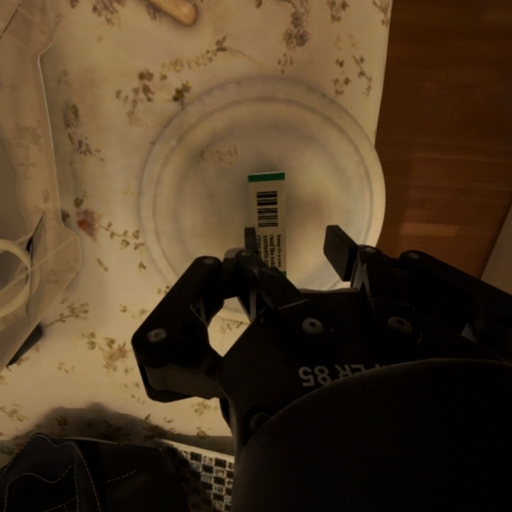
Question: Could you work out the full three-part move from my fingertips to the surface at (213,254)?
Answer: Looks like 0.064 meters to the left, 0.065 meters down and 0.098 meters forward.

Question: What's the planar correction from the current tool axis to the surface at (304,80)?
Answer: The offset is 0.032 meters to the right and 0.111 meters up.

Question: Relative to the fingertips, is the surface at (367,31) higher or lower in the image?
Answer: In the image, the surface at (367,31) appears higher than the fingertips.

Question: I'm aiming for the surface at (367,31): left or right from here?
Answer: Right.

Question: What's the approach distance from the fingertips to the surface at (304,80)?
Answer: Roughly 0.136 meters.

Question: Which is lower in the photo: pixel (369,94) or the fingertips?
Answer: The fingertips are lower in the photo.

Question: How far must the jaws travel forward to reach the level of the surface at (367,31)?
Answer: 0.173 meters forward.

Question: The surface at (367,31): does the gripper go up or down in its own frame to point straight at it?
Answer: For pointing at the surface at (367,31), the required vertical shift in the gripper frame is up.

